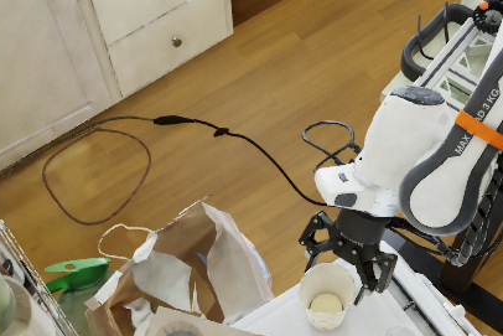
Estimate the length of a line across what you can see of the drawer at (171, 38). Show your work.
Physical span ≈ 43.1 cm
Edges: (113, 71), (224, 9)
Apparent span = √((224 - 113)² + (71 - 9)²) = 127 px
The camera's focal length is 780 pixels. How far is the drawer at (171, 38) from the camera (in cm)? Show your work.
Depth = focal length · physical span / apparent span = 780 · 43.1 / 127 = 264.7 cm
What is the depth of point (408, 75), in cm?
160.8
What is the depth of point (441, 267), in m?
2.202
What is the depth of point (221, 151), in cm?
255.4
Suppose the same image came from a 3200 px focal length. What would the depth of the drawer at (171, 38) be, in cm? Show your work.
Depth = focal length · physical span / apparent span = 3200 · 43.1 / 127 = 1086.0 cm
